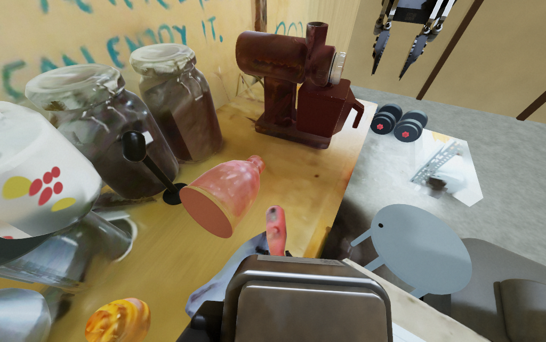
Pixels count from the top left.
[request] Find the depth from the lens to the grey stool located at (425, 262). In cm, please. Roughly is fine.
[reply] 59 centimetres
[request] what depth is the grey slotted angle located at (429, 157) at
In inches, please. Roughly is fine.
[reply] 49 inches
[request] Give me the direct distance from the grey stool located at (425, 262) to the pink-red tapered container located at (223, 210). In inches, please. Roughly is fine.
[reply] 27 inches
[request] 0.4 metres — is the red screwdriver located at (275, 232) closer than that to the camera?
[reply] yes
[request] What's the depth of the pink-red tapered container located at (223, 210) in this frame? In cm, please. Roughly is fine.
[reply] 25 centimetres
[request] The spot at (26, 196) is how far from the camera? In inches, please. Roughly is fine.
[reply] 6 inches
